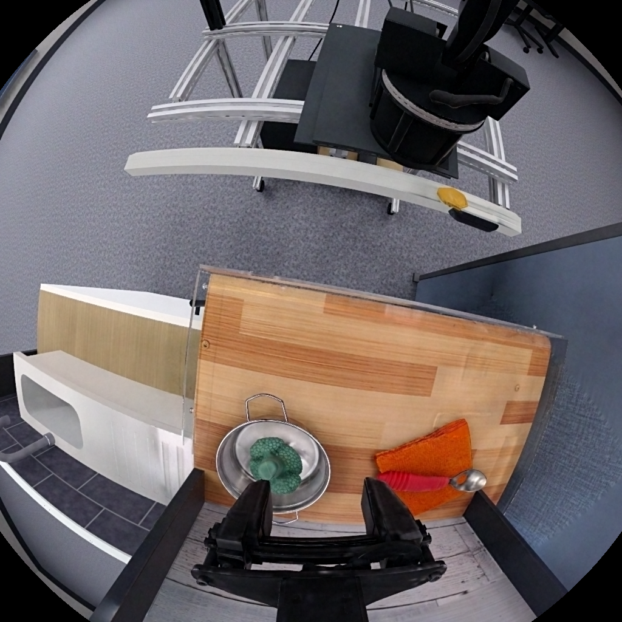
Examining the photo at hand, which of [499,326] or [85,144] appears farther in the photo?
[85,144]

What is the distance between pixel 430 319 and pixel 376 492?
0.534 feet

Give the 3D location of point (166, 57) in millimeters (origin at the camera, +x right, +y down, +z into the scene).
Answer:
(-790, -1388, 792)

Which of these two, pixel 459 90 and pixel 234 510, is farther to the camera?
pixel 459 90

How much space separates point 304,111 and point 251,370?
0.261 metres

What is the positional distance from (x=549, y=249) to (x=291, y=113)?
1.309ft

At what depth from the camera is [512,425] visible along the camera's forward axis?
229mm

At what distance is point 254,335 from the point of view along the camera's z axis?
0.224 m

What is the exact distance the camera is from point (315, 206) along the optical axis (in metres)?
0.818

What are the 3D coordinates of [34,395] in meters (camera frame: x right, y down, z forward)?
(-0.471, 0.143, 0.250)

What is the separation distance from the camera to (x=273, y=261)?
821 millimetres

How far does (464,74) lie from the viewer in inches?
4.89

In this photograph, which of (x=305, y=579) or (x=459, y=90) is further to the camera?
(x=459, y=90)

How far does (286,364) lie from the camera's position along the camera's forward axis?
0.225 meters

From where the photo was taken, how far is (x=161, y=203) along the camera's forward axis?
2.665 ft

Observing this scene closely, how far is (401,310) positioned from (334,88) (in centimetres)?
24.5

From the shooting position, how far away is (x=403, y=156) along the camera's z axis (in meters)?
0.207
